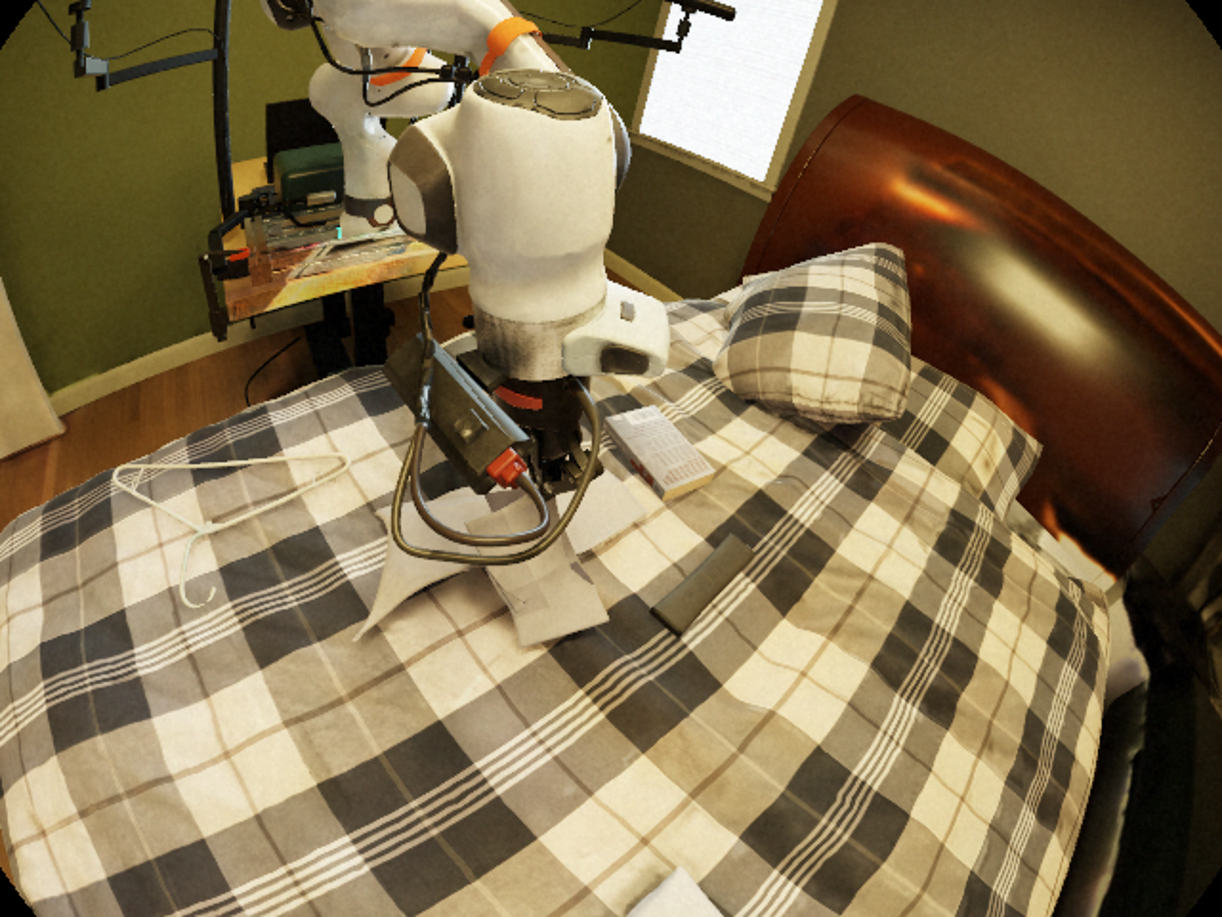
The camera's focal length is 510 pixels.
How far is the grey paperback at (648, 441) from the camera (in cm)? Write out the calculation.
True span ~ 17.7 cm
Edges: (622, 412), (692, 490)
Apparent span = sqrt((692 - 622)**2 + (490 - 412)**2) = 105 px
Depth = focal length * true span / apparent span = 510 * 17.7 / 105 = 86.0 cm
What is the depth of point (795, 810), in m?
0.435
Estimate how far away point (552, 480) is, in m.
0.421
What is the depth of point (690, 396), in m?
0.975
